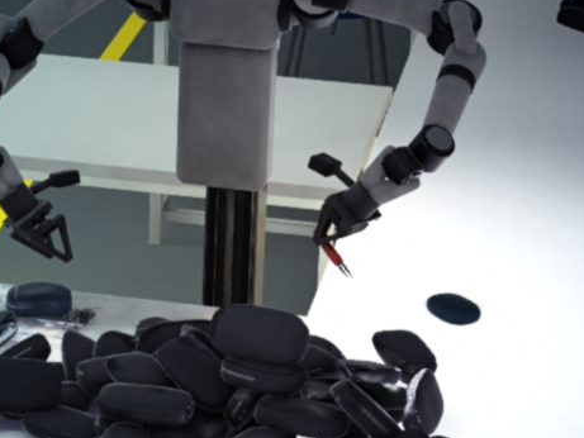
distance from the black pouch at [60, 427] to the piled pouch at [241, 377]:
0.30 m
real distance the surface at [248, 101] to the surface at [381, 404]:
0.95 m
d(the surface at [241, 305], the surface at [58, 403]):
0.34 m
